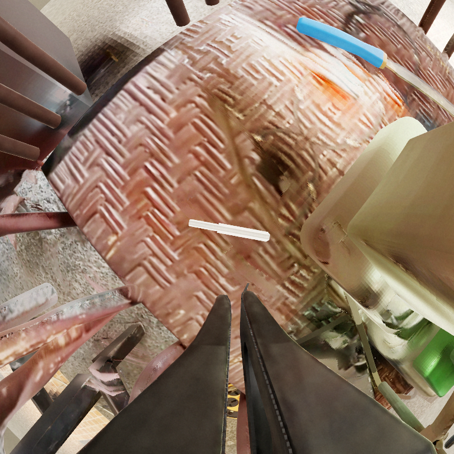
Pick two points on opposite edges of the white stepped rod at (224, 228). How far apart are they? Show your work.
True size ≈ 6.6 cm
Edge pixels: (189, 222), (269, 237)
Size in pixels = √((269 - 189)² + (237 - 222)²) = 81 px
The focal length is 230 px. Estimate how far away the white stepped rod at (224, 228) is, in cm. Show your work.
Depth = focal length × true size / size in pixels = 230 × 6.6 / 81 = 18.7 cm
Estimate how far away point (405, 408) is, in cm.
9.4
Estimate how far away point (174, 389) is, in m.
0.031
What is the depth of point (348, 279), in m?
0.146
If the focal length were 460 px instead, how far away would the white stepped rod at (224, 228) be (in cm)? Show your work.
Depth = focal length × true size / size in pixels = 460 × 6.6 / 81 = 37.5 cm
